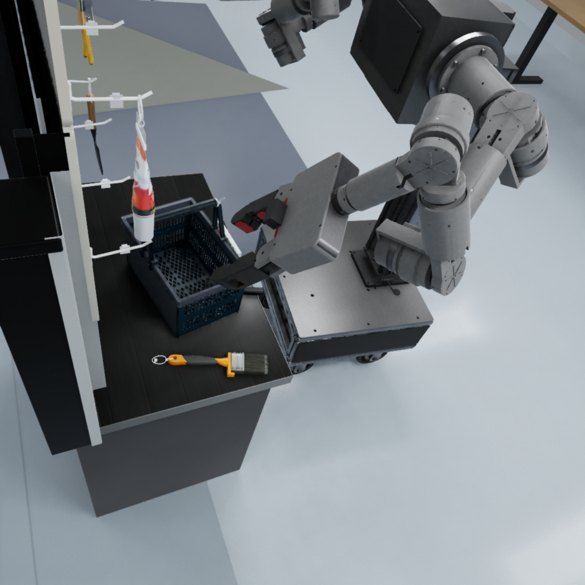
Is the spot at (234, 549) less than 3.5 m out from the lens? Return JSON. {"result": true}
I need to know if the dark blue crate at (168, 300) is closer than 3 m to the camera. Return JSON. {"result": true}
Depth of the spot at (68, 551) from the viewer? I need it in metres. Return JSON. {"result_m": 1.48}
In terms of distance from the camera, does the spot at (469, 153) exceed the spot at (71, 315)? Return JSON. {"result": true}
depth of the spot at (239, 159)
I need it in metres. Return JSON. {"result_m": 2.80}
Give an estimate of the distance between the dark blue crate at (168, 300) and the spot at (71, 315). I need it in metres. Return JSON. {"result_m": 0.48}
Estimate the distance from the camera to the spot at (93, 526). I need it in metres. Return JSON. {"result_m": 1.53}
Report the depth value at the spot at (229, 529). I need it in metres. Return JSON. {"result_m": 1.61}
